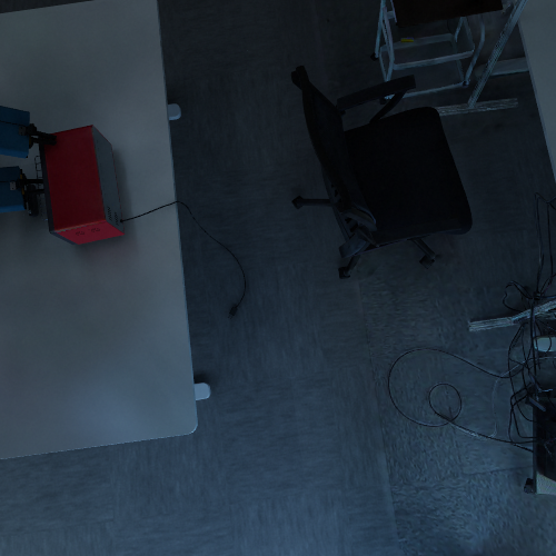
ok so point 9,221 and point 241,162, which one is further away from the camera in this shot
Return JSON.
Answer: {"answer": "point 241,162"}
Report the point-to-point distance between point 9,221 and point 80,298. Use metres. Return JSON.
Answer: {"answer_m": 0.38}
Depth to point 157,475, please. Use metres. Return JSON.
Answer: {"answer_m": 2.63}
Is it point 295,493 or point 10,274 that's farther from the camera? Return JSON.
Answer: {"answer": "point 295,493"}
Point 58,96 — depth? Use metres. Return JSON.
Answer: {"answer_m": 2.18}
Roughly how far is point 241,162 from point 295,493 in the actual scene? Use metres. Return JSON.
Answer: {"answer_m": 1.52}
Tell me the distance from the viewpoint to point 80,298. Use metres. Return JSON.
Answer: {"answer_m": 2.04}
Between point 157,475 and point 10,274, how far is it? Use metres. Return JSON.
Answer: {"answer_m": 1.10}
